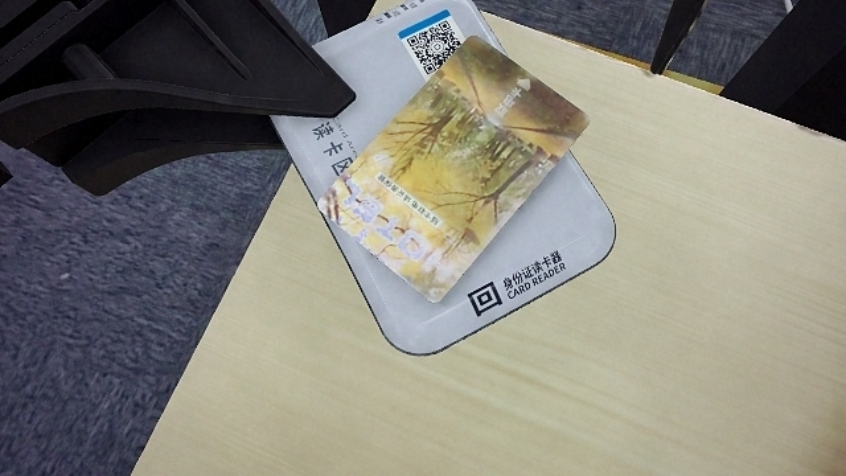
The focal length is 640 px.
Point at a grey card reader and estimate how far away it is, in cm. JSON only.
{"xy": [493, 288], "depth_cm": 21.1}
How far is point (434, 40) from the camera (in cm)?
23.5
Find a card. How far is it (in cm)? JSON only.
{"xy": [481, 159], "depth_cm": 21.9}
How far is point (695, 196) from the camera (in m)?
0.37
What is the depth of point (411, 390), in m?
0.34
